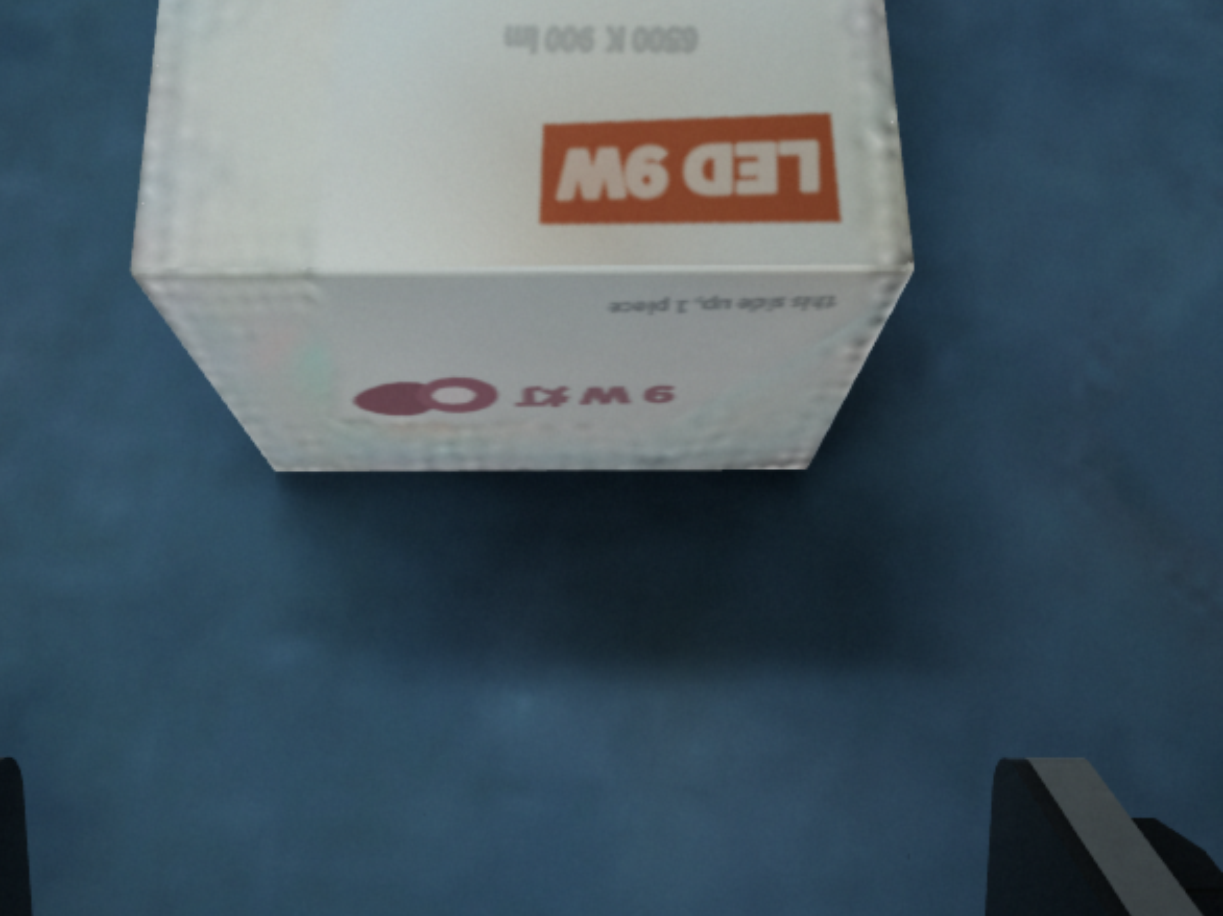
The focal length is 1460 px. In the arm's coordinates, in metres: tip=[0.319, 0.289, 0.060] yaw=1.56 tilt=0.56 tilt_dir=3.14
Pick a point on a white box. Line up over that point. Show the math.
White box: at (650, 30)
Where the gripper would land: (535, 853)
Offset right in the picture ~ 0.017 m
Offset up in the picture ~ 0.106 m
Picture right, in the arm's axes = (cos(yaw), sin(yaw)) = (cos(1.56), sin(1.56)) = (0.011, 1.000)
Picture up, in the arm's axes = (-sin(yaw), cos(yaw)) = (-1.000, 0.011)
Move = offset right * picture right + offset up * picture up = 0.017 * (0.011, 1.000) + 0.106 * (-1.000, 0.011) = (-0.106, 0.018) m
Goal = tip + move = (0.319, 0.289) + (-0.106, 0.018) = (0.213, 0.307) m
Length of the move = sqrt((-0.106)**2 + 0.018**2) = 0.108 m
Lined up to begin with (within 0.02 m)? 0.108 >= 0.02, so no
